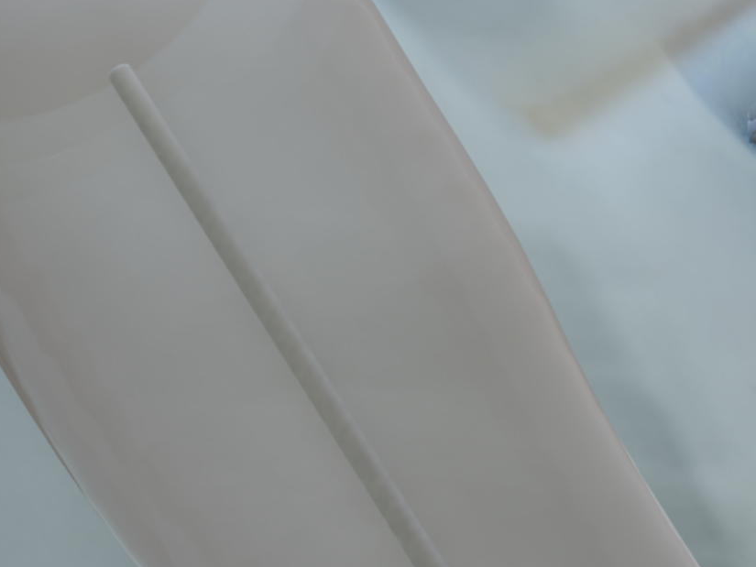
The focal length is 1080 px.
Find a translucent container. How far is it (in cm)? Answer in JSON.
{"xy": [324, 363], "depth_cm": 10.6}
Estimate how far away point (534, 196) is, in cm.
24.4
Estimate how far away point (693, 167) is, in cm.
28.1
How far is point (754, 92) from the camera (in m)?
0.319
